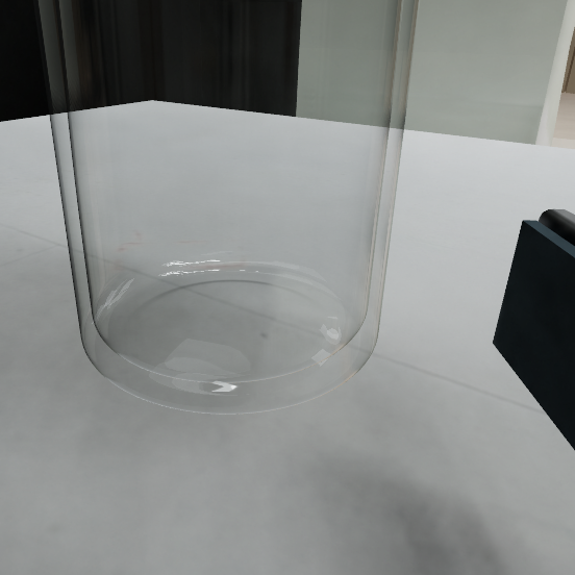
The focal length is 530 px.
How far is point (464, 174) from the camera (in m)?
0.289
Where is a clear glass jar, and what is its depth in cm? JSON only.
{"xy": [214, 151], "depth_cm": 8.4}
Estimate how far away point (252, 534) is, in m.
0.084
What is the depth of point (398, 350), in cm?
13.2
